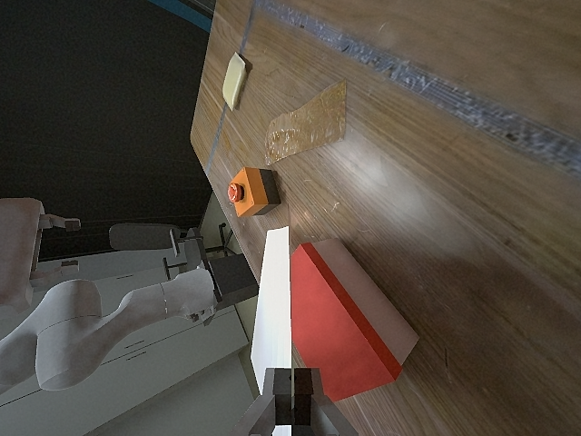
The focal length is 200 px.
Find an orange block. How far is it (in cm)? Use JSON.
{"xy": [253, 189], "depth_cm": 37.2}
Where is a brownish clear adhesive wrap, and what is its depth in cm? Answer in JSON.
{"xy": [329, 111], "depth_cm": 30.5}
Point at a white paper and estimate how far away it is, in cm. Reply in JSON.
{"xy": [269, 305], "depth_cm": 29.0}
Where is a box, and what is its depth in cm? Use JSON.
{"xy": [390, 322], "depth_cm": 23.4}
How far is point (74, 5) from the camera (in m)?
1.101
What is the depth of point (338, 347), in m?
0.226
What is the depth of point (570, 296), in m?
0.158
